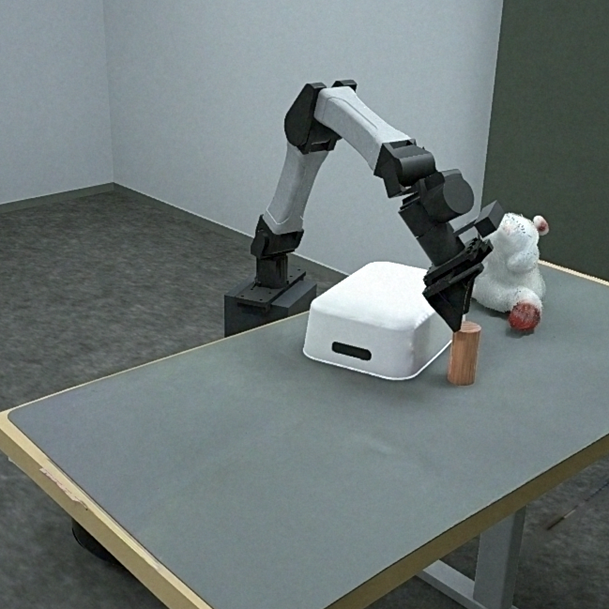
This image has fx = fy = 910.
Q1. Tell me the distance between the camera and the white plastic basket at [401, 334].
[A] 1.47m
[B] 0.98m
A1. [A]

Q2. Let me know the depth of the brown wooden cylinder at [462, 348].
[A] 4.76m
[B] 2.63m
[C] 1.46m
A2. [C]

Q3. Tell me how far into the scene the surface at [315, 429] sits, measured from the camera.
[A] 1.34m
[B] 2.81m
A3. [A]

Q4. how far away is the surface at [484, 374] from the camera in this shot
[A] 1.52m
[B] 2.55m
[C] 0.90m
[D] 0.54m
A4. [A]

